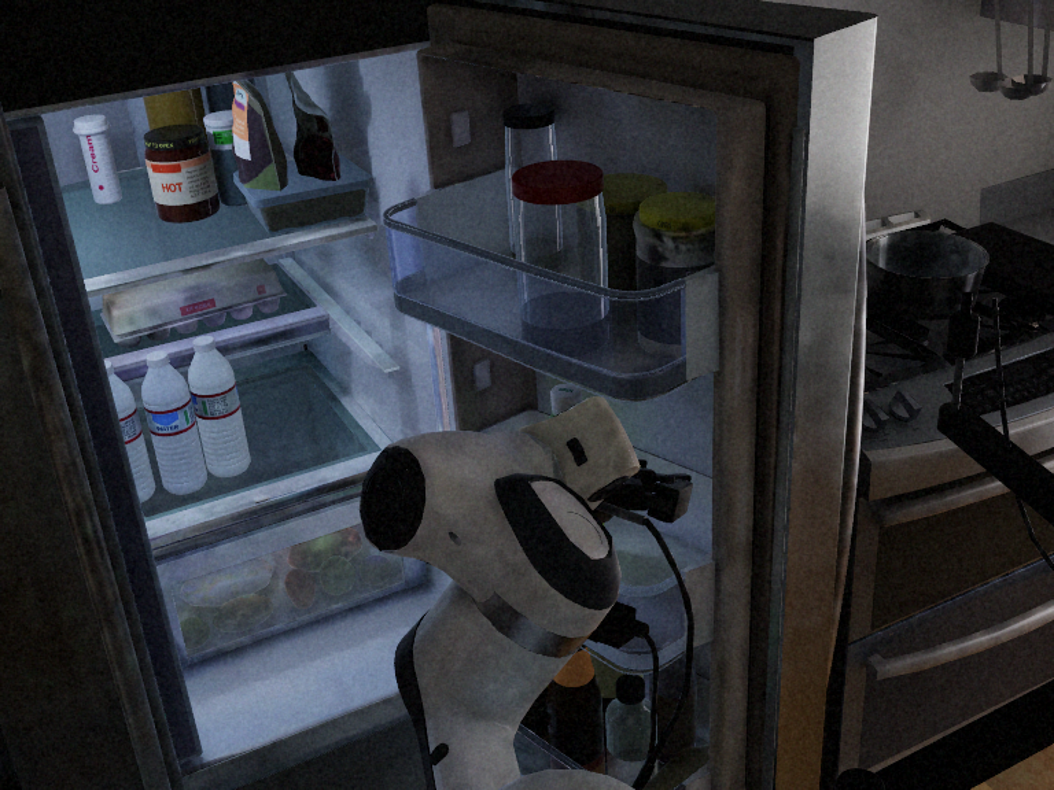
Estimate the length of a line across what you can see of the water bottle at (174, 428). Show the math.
Actual span ≈ 5.9 cm
Edge pixels: (151, 434), (196, 424)
Span in the image = √((196 - 151)² + (434 - 424)²) = 46 px
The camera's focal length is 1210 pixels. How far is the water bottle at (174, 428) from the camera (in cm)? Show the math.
Distance from the camera = focal length · actual span / span in the image = 1210 · 5.9 / 46 = 155.2 cm
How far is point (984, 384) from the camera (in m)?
2.13
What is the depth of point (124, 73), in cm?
112.9
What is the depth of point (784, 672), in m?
1.21
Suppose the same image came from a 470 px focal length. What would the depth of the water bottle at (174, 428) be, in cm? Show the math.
Distance from the camera = focal length · actual span / span in the image = 470 · 5.9 / 46 = 60.3 cm
